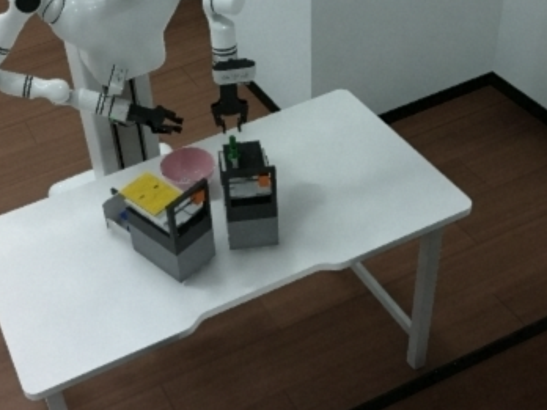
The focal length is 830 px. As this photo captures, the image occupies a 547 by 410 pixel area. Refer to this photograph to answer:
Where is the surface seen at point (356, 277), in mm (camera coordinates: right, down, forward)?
(281, 250, 3021)

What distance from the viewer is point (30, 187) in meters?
3.399

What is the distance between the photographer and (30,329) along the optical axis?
194.6cm

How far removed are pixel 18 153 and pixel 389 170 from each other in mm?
1902

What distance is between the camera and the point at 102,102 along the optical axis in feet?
6.960

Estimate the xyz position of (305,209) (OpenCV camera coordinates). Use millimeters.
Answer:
(81, 11, 2213)

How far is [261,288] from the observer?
6.653 feet

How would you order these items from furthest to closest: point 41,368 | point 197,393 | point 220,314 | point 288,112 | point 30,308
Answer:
point 220,314 > point 197,393 > point 288,112 > point 30,308 > point 41,368

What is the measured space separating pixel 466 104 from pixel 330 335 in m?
1.370

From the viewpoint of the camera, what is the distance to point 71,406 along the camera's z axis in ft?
8.706

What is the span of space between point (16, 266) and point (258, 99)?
1.901 metres

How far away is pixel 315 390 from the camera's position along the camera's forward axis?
2694 millimetres

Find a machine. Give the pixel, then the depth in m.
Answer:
(184, 244), 1.970 m

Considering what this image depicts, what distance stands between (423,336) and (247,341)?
570mm

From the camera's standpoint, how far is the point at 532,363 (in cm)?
276.2

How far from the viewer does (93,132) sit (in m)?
2.539

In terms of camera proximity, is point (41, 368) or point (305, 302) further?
point (305, 302)

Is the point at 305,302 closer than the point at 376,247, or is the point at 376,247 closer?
the point at 376,247
